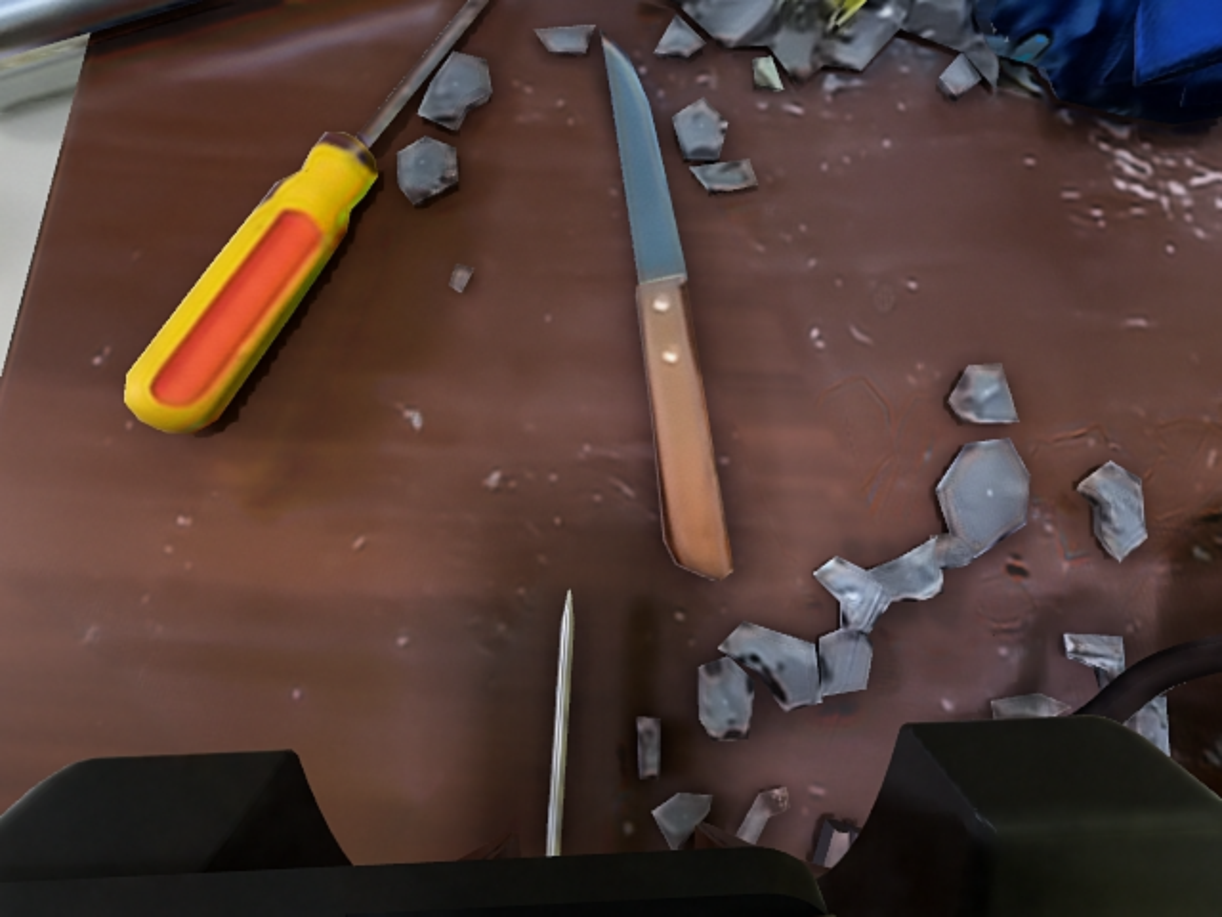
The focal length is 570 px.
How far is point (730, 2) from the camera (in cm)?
24.7
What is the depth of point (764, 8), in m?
0.244
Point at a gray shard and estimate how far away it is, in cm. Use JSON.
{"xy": [976, 404], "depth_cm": 20.8}
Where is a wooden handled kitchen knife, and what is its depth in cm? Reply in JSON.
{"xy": [661, 281], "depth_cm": 21.8}
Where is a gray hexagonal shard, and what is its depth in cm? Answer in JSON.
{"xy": [995, 490], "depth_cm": 20.2}
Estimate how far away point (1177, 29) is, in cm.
18.9
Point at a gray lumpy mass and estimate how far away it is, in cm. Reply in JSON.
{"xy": [961, 16], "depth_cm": 24.5}
